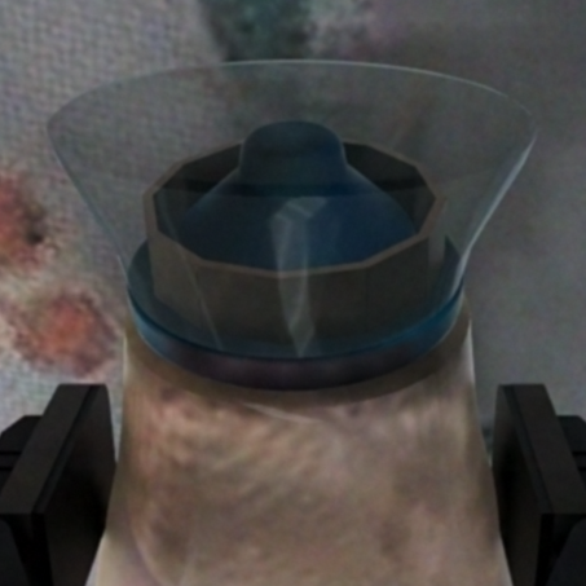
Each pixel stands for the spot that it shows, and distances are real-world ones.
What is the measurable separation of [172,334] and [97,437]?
0.036 m

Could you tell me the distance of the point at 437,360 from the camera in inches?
5.18

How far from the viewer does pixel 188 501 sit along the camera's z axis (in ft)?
0.450

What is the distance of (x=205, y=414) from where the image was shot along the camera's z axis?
129 millimetres

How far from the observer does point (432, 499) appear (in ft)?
0.452

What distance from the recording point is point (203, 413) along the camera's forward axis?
0.423 ft

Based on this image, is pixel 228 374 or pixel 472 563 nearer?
pixel 228 374

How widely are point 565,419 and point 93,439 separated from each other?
0.071 meters

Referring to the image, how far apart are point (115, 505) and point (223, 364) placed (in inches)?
1.64

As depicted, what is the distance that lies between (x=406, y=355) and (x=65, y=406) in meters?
0.055

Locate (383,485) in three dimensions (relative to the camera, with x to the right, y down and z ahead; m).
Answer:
(0.012, 0.026, 0.133)

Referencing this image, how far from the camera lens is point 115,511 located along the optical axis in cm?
15.3

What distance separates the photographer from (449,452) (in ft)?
0.451

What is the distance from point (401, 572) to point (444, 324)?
3.7cm

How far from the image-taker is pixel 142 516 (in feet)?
0.474

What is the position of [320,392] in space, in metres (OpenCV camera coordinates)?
(0.003, 0.012, 0.126)

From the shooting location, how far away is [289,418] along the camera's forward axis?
0.414 feet

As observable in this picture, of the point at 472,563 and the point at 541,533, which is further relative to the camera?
the point at 472,563

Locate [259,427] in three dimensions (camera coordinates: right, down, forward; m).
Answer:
(-0.004, 0.017, 0.127)
